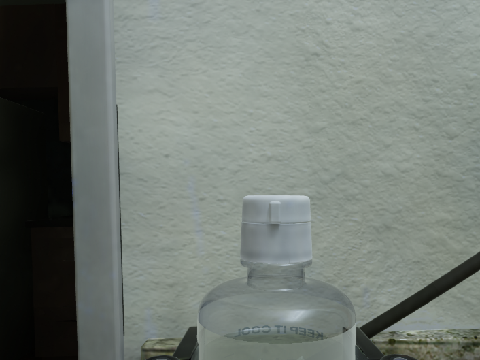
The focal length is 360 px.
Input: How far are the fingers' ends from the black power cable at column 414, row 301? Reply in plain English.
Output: Approximately 10.5 centimetres.
